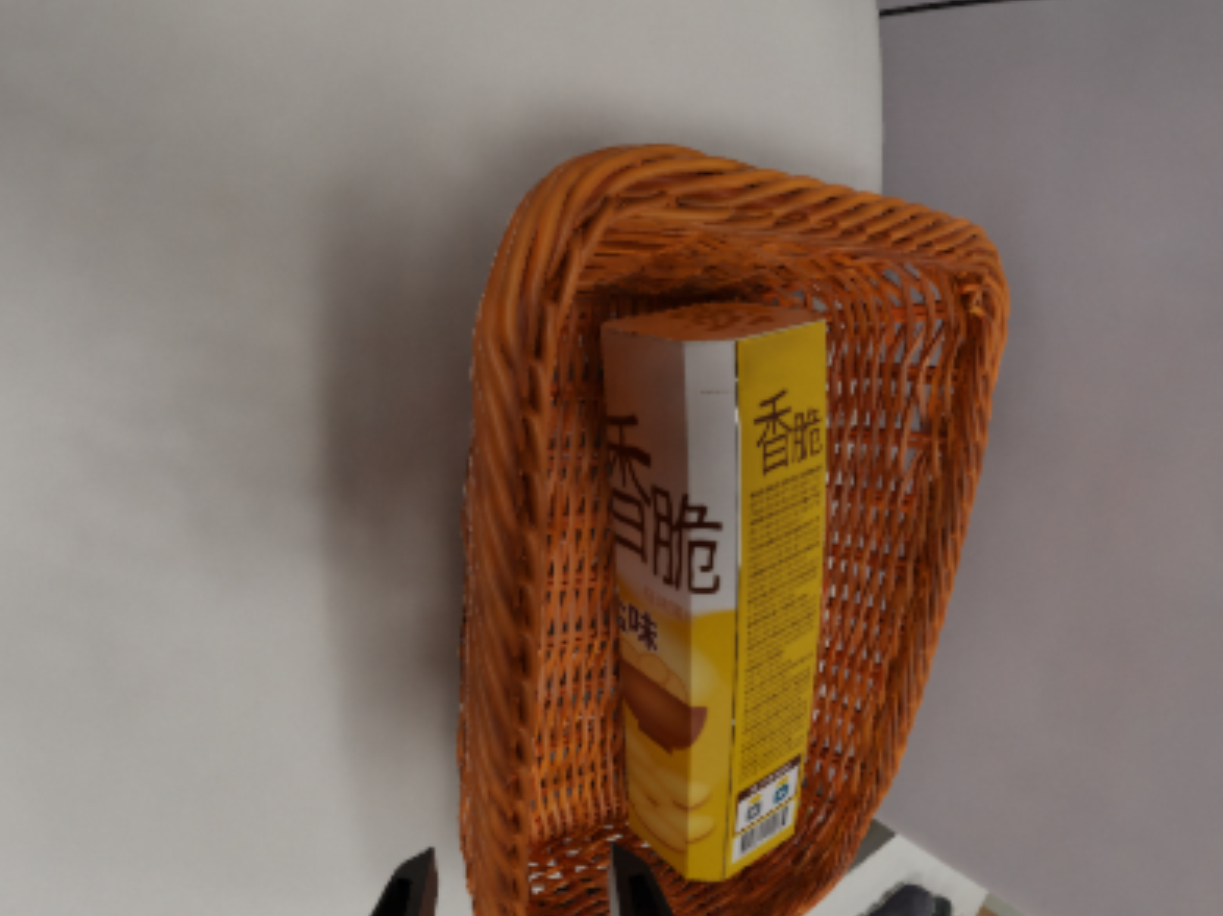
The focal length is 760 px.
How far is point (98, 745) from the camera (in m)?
0.196
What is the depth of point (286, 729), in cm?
22.9
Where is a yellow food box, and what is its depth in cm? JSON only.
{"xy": [699, 801], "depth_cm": 24.1}
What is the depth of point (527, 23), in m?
0.216
